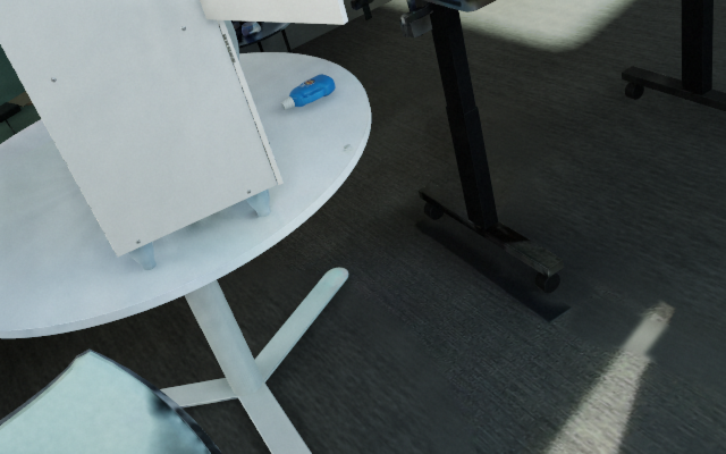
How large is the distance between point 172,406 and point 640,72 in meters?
2.350

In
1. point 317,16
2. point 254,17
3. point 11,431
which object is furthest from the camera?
point 254,17

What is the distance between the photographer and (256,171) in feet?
4.075

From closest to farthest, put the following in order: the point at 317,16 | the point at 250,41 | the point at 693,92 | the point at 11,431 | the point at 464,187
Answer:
the point at 11,431 → the point at 317,16 → the point at 464,187 → the point at 693,92 → the point at 250,41

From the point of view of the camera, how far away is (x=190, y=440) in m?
0.743

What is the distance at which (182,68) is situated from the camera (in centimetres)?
111.6

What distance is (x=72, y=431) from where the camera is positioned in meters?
0.699

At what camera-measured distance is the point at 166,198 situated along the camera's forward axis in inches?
47.14

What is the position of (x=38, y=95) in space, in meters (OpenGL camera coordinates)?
(-0.445, 0.179, -1.051)

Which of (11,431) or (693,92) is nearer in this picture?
(11,431)

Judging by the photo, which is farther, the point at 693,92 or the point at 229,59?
the point at 693,92

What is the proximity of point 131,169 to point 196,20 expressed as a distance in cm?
24.3

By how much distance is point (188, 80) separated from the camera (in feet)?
3.700

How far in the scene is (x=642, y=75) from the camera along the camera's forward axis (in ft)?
8.711

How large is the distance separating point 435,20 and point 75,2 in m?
1.031

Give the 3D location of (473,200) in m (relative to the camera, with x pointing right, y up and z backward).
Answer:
(0.309, 0.074, -2.146)

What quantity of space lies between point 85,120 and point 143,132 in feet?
0.271

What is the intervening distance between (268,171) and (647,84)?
182.9 cm

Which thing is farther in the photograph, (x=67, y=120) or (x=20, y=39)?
(x=67, y=120)

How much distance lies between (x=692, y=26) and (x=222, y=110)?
1.760 meters

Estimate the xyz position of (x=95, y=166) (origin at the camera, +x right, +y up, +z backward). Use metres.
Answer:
(-0.392, 0.089, -1.129)

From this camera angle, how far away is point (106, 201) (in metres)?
1.159

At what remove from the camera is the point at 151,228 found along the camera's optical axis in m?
1.210
